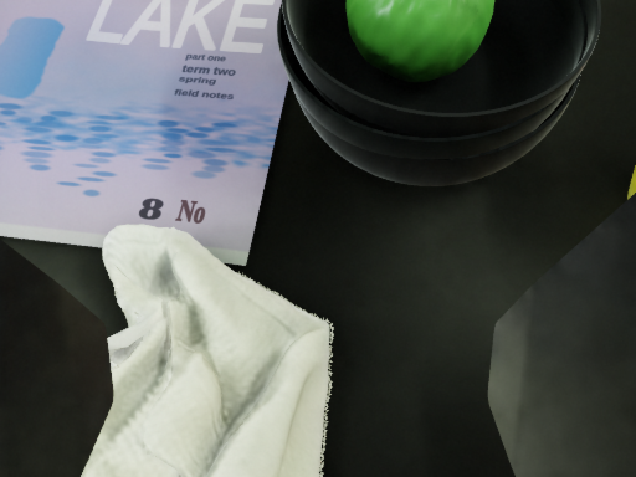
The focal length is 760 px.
Is the lowest black bowl at 476,165 farther from the camera than the point at 246,132? True or false?
Answer: False.
How far do you reckon the lowest black bowl at 476,165 is from the point at 139,139? Roughly is fine.
Answer: 21 centimetres.
For this image, is the camera closer to the point at 121,22 or not, when compared with the point at 70,266? True or false?
Answer: False.
Give the depth of the point at 323,414 relative to the camera. Roughly is fine.
Answer: 37 centimetres.
Which is the more distant of the point at 565,306 and the point at 139,139?
Answer: The point at 139,139.
Estimate the camera's range to the point at 363,435. Roughly is fine.
Answer: 38 centimetres.
dist the point at 121,22 to the point at 323,414? Roughly is fine.
Answer: 31 centimetres.
